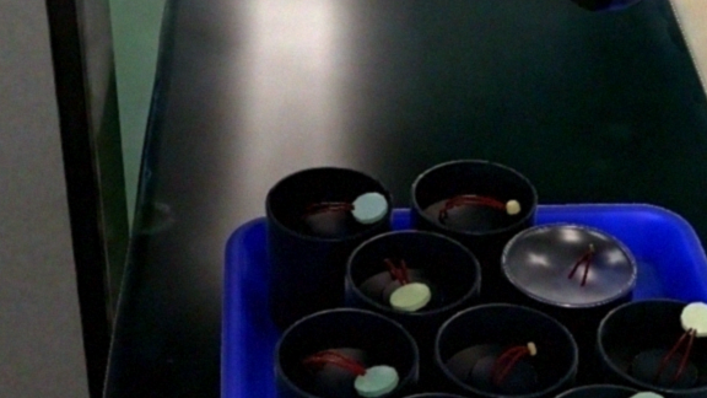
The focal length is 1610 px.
The distance between the lens and point (311, 105) is 996 mm.
The distance between the lens and point (635, 216) is 862 mm.
The distance between the lens and point (604, 338) is 724 mm.
The distance between the lens and point (171, 91) is 1008 mm.
